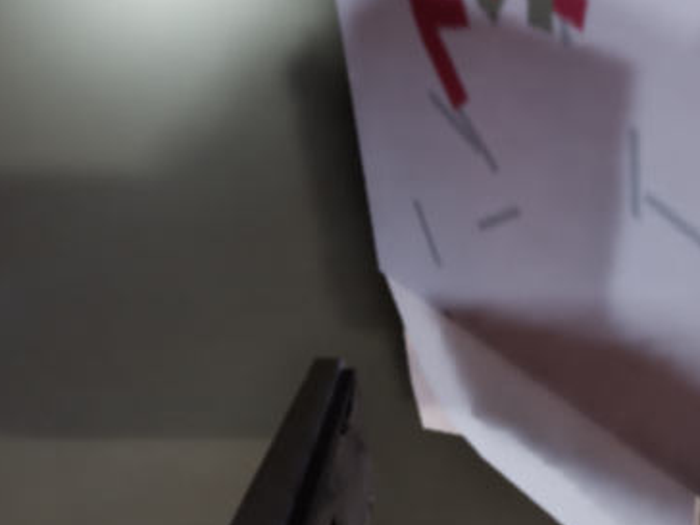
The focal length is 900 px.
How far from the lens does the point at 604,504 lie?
111 mm

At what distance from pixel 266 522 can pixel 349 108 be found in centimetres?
5.6

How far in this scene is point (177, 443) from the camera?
166 mm

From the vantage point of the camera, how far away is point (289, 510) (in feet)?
0.332

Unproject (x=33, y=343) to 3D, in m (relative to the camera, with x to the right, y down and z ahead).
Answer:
(-0.049, 0.014, 0.159)

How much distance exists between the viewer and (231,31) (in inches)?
4.88

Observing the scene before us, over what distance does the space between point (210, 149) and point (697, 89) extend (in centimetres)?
7.8

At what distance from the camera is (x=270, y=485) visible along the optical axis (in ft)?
0.344

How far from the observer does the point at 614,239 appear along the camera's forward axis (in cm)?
8.7

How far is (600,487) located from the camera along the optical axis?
0.109m

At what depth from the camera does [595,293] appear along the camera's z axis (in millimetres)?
92

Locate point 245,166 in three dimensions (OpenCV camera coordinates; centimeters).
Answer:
(-1.3, -1.3, 13.4)

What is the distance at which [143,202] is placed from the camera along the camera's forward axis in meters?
0.140

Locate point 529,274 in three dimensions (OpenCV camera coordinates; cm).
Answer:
(2.1, 0.1, 10.2)
